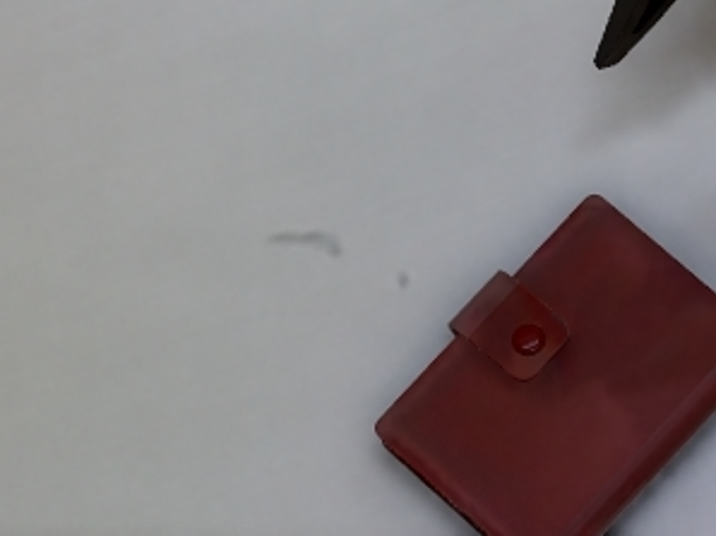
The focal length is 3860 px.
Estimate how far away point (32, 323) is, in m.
1.29
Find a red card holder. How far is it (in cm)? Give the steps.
Position in the image: (573, 380)
Edge pixels: (451, 508), (678, 262)
Apparent size = √((678 − 451)² + (508 − 262)²) = 335 px
True size ≈ 10.9 cm
Depth = focal length × true size ÷ apparent size = 3860 × 10.9 ÷ 335 = 125.6 cm
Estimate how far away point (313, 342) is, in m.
1.28
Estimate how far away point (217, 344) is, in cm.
128.4
